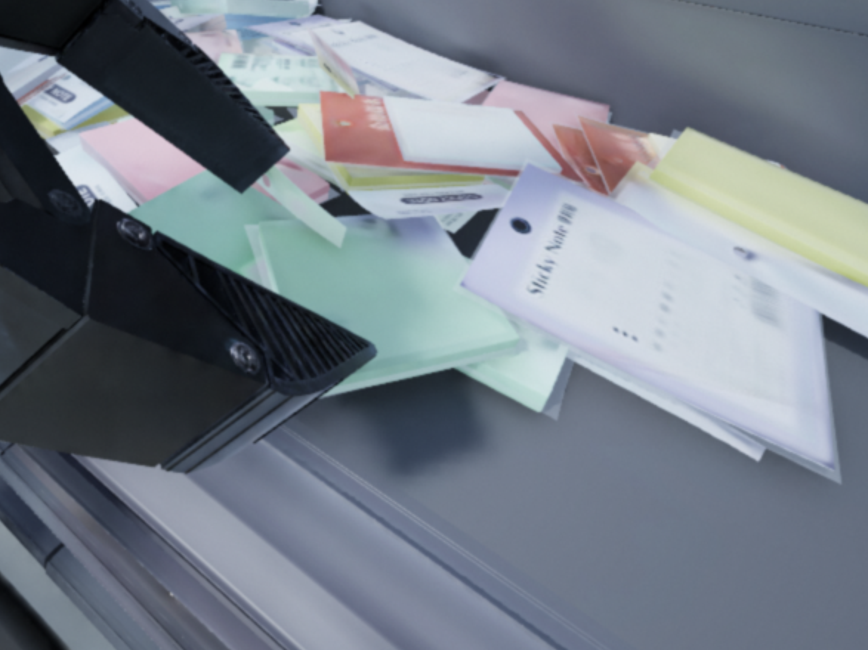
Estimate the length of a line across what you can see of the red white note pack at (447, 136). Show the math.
Physical size ≈ 12.6 cm
Endpoints: (321, 126), (554, 146)
Apparent size = √((554 − 321)² + (146 − 126)²) = 234 px
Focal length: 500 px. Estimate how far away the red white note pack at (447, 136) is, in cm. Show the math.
Depth = focal length × physical size / apparent size = 500 × 12.6 / 234 = 26.9 cm
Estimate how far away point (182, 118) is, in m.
0.17
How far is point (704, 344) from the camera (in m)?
0.18
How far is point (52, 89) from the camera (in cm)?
28.1
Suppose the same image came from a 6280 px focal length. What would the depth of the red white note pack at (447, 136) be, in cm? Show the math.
Depth = focal length × physical size / apparent size = 6280 × 12.6 / 234 = 338.2 cm
